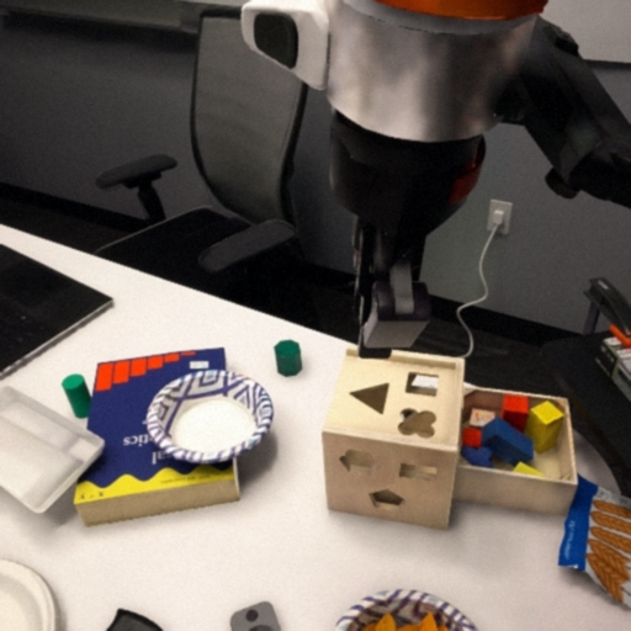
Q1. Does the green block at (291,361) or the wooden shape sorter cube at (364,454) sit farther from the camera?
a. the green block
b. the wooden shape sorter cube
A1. a

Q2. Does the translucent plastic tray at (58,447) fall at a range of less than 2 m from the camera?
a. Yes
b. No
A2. a

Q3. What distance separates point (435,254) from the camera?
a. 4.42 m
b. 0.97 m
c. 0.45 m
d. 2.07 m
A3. d

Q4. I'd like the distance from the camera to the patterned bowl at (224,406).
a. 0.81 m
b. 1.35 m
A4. a

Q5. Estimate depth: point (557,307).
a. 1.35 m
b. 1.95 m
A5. b

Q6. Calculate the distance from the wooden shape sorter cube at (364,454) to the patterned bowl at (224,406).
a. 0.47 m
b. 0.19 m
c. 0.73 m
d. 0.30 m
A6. b

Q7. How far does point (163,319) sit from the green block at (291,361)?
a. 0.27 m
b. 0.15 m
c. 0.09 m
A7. a

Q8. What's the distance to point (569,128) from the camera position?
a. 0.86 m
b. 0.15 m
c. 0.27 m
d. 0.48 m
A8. c

